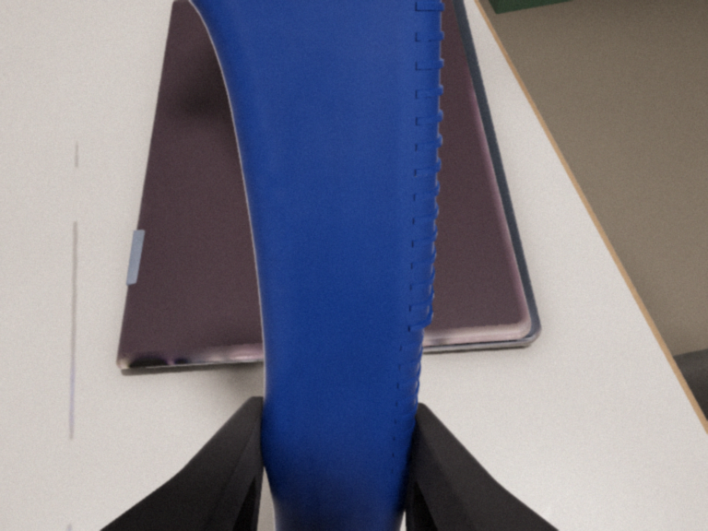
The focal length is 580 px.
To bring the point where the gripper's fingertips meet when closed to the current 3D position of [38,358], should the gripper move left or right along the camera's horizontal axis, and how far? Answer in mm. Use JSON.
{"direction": "left", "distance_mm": 185}

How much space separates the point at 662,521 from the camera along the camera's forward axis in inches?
11.09

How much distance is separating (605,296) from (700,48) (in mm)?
1568

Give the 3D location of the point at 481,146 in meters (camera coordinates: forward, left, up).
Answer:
(0.384, -0.085, 0.079)

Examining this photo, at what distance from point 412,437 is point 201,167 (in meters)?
0.32

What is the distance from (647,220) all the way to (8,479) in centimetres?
129.6

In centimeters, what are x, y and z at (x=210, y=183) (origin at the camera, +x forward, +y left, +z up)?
(38.0, 9.4, 5.4)

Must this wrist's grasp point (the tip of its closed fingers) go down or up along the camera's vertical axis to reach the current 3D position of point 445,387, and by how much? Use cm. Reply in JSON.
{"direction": "down", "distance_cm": 3.7}

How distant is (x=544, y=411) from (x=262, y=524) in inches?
6.27

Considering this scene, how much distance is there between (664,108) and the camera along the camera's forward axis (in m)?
1.45

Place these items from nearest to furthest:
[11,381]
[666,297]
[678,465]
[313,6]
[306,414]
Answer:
1. [313,6]
2. [306,414]
3. [678,465]
4. [11,381]
5. [666,297]

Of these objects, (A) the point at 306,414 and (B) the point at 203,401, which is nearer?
(A) the point at 306,414

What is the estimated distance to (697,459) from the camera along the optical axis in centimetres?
29.6

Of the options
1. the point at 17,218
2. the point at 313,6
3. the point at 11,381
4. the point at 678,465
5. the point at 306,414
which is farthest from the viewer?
the point at 17,218

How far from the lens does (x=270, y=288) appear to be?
8.9 cm

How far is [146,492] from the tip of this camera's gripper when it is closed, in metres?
0.23

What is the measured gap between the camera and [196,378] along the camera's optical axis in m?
0.33

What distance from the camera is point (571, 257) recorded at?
36.3cm

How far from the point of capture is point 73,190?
1.352ft

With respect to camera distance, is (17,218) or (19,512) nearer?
(19,512)

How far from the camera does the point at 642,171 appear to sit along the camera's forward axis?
135.0cm

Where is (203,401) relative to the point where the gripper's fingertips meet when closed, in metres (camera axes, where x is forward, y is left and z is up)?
(0.210, 0.081, -0.045)

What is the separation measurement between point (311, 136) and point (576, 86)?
5.283 ft

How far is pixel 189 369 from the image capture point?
336 millimetres

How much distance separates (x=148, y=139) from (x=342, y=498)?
0.39 meters

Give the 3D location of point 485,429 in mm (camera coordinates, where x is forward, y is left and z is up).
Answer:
(309, -70, -88)

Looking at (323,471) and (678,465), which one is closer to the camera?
(323,471)
